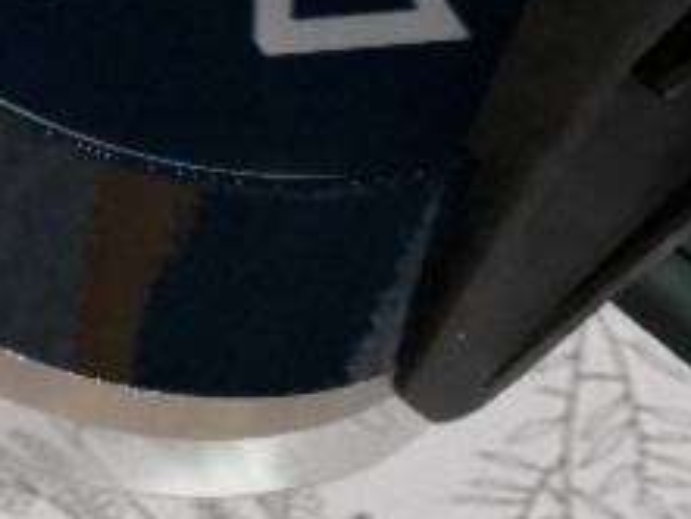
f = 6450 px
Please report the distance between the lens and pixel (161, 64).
Roughly 478 millimeters from the viewpoint.
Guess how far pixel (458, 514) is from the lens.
642 millimeters or so.
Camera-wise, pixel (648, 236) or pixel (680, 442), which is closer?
It looks like pixel (648, 236) is nearer.
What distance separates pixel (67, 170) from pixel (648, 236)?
Straight line: 52 millimeters.
